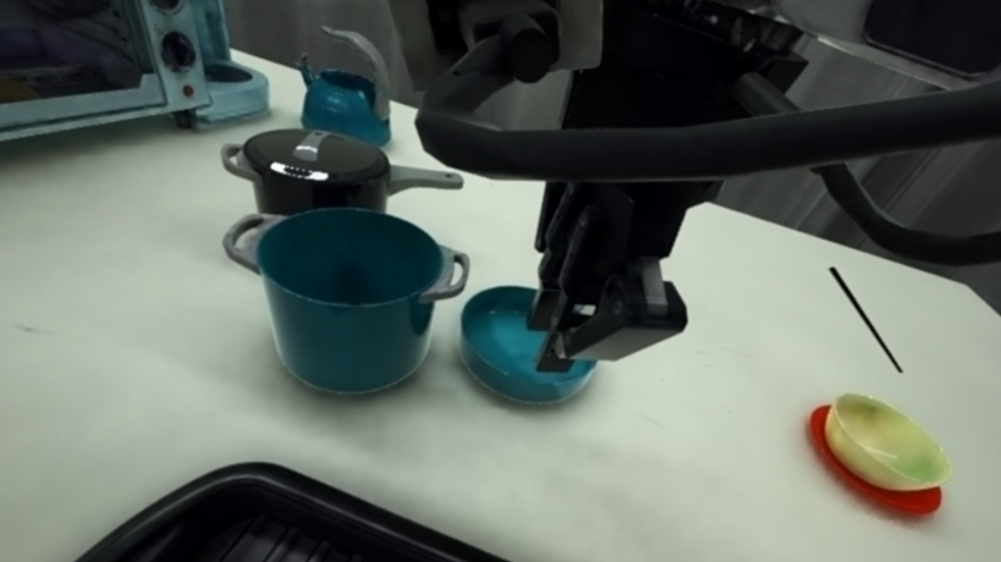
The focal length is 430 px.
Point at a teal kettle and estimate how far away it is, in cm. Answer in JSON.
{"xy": [320, 109], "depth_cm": 56.3}
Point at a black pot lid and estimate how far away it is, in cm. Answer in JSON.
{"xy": [282, 159], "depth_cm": 33.1}
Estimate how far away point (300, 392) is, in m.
0.282
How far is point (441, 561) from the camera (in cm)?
19.4
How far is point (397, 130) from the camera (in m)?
0.695
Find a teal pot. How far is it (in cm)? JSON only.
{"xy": [368, 307], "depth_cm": 23.8}
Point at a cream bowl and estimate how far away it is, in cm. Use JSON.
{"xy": [895, 462], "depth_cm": 34.2}
